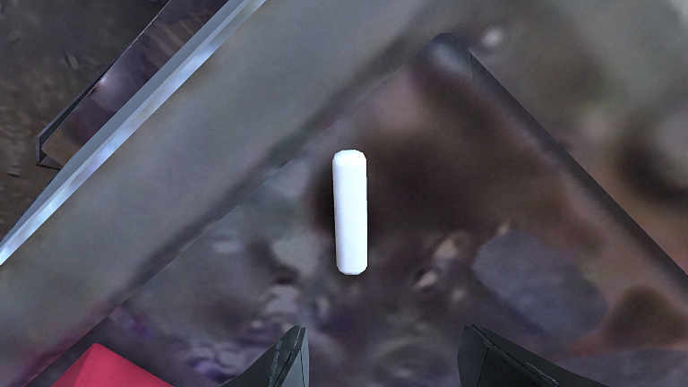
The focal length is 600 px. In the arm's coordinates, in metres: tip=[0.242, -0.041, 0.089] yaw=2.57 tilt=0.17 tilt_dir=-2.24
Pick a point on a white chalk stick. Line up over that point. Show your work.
White chalk stick: pixel (346, 164)
Spot straight below the gripper: (370, 194)
Error right in the image ~ -0.007 m
Error up in the image ~ 0.013 m
Image right, in the arm's axes = (cos(yaw), sin(yaw)) = (cos(2.57), sin(2.57)) = (-0.841, 0.541)
Image up, in the arm's axes = (-sin(yaw), cos(yaw)) = (-0.541, -0.841)
Move = error right * image right + error up * image up = -0.007 * (-0.841, 0.541) + 0.013 * (-0.541, -0.841) = (-0.001, -0.015) m
New position = tip + move = (0.242, -0.041) + (-0.001, -0.015) = (0.241, -0.056) m
Length of the move = sqrt((-0.001)**2 + (-0.015)**2) = 0.015 m
Lined up to begin with (within 0.02 m)? 0.015 < 0.02, so yes
